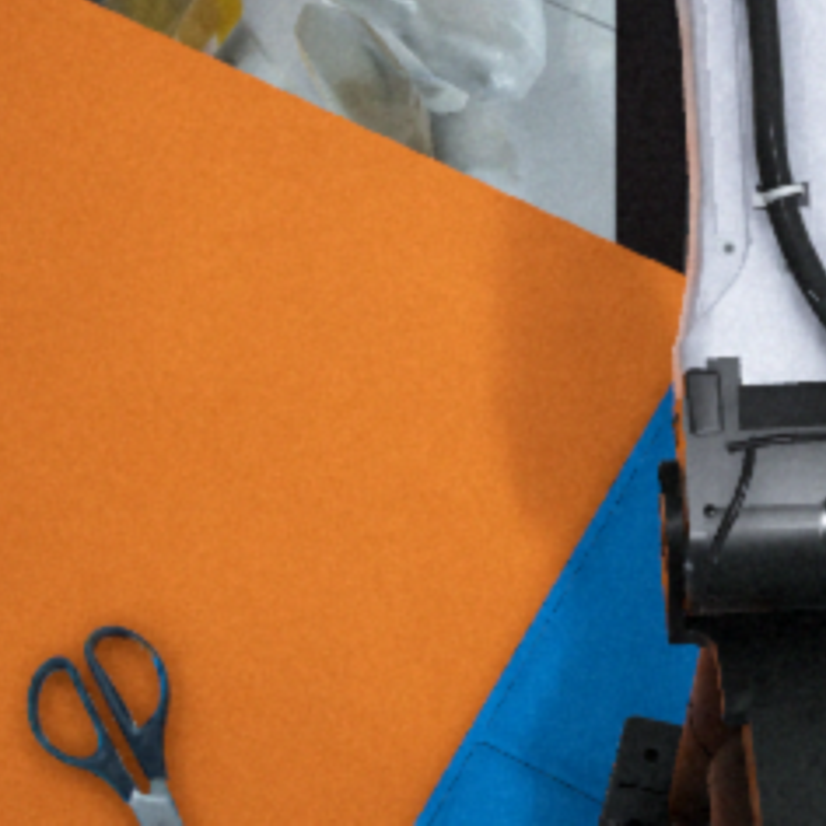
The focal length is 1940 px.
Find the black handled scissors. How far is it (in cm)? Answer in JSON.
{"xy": [148, 750], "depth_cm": 81.3}
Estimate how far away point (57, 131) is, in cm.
96.3
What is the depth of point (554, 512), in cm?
87.2
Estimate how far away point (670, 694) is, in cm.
83.2
